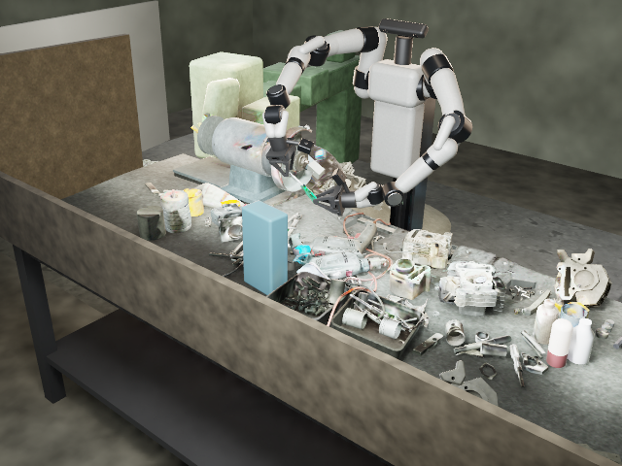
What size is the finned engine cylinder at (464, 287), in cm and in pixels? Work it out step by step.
Real size ≈ 17.6 cm
Endpoints: (440, 284), (505, 293)
Size in the image = sqrt((505 - 440)^2 + (293 - 284)^2) = 66 px
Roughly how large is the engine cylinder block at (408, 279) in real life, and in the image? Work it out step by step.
Real size ≈ 11.8 cm
Endpoints: (389, 279), (430, 279)
Size in the image = 430 - 389 = 41 px
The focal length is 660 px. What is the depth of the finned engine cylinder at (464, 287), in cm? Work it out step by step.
Distance from the camera = focal length * real size / size in the image = 660 * 17.6 / 66 = 176.0 cm
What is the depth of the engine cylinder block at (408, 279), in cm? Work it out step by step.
Distance from the camera = focal length * real size / size in the image = 660 * 11.8 / 41 = 190.0 cm
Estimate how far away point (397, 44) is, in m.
2.253
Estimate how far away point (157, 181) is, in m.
2.653
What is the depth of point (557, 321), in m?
1.605
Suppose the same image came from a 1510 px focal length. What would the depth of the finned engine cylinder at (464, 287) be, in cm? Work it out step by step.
Distance from the camera = focal length * real size / size in the image = 1510 * 17.6 / 66 = 402.7 cm
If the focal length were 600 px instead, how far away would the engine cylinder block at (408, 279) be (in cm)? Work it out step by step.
Distance from the camera = focal length * real size / size in the image = 600 * 11.8 / 41 = 172.7 cm
